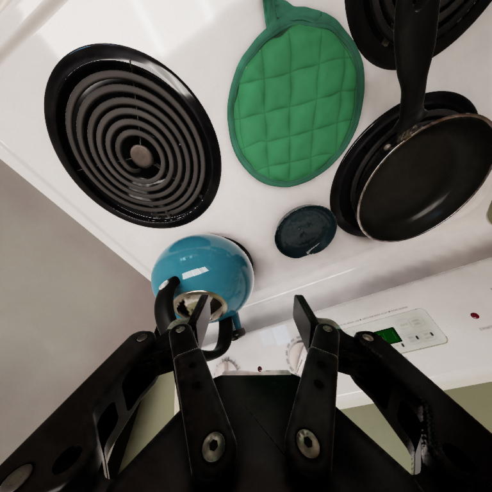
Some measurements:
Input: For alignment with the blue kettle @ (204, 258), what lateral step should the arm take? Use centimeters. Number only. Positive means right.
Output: -7.2
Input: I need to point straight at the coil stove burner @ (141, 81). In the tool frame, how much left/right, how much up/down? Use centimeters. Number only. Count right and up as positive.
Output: -13.4, 23.2
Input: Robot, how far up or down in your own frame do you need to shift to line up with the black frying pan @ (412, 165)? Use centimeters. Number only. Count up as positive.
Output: 14.8
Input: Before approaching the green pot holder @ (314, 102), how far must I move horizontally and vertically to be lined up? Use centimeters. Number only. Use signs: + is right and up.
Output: 9.0, 22.1
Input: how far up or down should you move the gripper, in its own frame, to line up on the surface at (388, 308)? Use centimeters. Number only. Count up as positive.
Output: -9.5
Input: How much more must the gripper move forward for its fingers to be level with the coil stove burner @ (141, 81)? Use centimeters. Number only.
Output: 11.9
